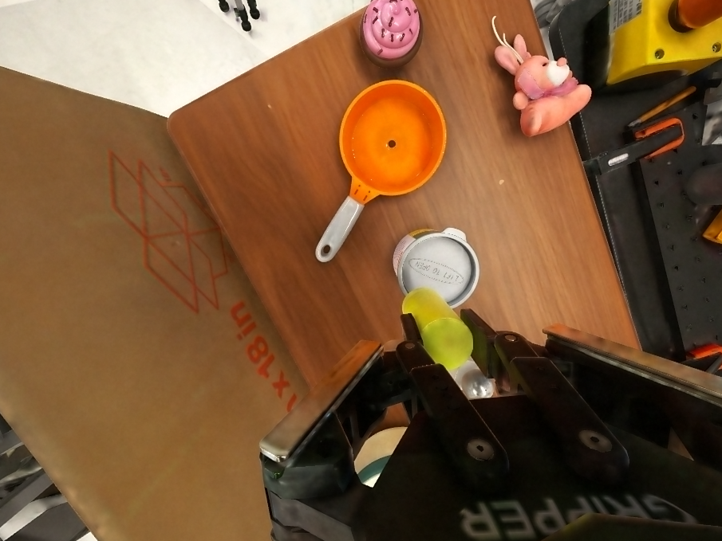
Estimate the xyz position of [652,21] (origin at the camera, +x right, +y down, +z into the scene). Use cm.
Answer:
(24.6, -21.0, 22.1)

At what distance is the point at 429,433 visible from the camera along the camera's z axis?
7.8 cm

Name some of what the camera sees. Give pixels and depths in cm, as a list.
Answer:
- pink toy cupcake (393, 37): 19.9 cm
- emergency stop button box (671, 45): 22.3 cm
- orange pan (386, 114): 24.4 cm
- pink bunny plush toy (539, 79): 21.6 cm

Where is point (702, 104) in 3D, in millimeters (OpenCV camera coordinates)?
(351, -172, 272)

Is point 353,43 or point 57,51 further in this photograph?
point 57,51

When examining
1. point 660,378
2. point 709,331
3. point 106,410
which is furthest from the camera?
point 709,331

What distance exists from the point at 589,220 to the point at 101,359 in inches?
16.15

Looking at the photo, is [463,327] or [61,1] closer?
[463,327]

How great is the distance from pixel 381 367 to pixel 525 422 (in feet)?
0.170

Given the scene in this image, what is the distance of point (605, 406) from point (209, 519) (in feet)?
0.829

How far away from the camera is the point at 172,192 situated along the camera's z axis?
0.274m

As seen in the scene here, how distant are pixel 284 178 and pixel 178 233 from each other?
0.112 meters

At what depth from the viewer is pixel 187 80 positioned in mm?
931

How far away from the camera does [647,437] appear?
0.088 m

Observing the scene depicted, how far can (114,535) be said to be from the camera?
15.7cm

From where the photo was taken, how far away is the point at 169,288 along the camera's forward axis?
0.236 metres

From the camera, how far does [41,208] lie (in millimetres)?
177

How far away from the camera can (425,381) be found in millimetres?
89
